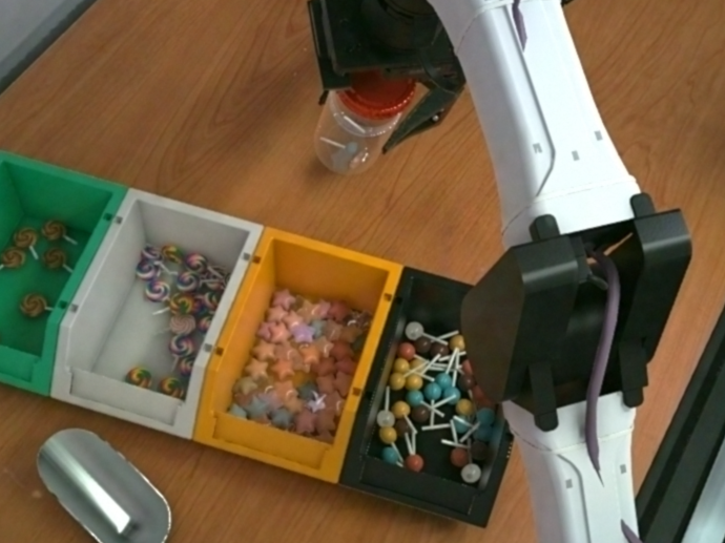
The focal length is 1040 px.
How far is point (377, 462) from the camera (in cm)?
80.5
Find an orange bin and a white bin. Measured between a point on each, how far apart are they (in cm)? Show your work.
Orange bin: pixel (367, 283), depth ≈ 87.9 cm
White bin: pixel (109, 347), depth ≈ 88.7 cm
Gap across the image ≈ 22.6 cm
Depth gap = 88.7 − 87.9 = 0.8 cm
Total distance = √(gap across the image² + depth gap²) = √(22.6² + 0.8²) = 22.6 cm
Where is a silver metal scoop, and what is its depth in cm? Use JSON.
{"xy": [79, 455], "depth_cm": 80.4}
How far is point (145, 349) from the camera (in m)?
0.888
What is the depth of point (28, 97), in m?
1.020
